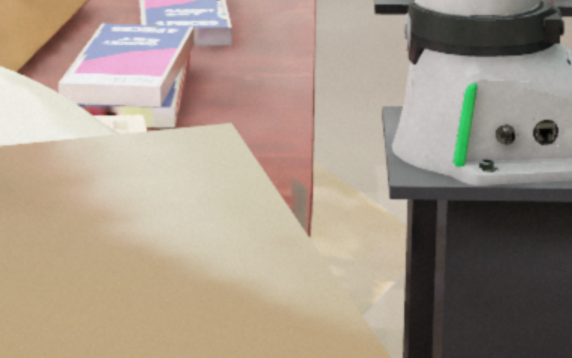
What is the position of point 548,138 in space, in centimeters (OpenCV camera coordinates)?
(23.0, -3.5, 169.9)

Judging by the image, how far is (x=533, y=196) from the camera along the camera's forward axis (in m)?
1.67

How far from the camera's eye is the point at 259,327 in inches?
26.79

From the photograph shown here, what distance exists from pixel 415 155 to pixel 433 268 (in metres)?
0.71

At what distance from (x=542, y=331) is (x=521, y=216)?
4.49 inches

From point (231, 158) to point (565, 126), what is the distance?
0.89 metres

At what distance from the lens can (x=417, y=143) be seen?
171.9 cm

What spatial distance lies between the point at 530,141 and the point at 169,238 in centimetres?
97.6

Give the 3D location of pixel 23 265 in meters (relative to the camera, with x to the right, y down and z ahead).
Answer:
(-0.099, 0.033, 0.731)

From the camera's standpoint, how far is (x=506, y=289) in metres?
1.75

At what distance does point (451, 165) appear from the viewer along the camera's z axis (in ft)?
5.56

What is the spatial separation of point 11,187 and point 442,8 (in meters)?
0.91

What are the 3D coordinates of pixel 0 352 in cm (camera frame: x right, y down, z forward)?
(-9.7, 5.9, 65.9)

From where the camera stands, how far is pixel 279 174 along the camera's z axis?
1.72m

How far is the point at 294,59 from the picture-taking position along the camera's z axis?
206.3cm

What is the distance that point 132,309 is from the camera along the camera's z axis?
69.4 cm

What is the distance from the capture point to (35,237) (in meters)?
0.76

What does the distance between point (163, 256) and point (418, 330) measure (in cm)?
171.9
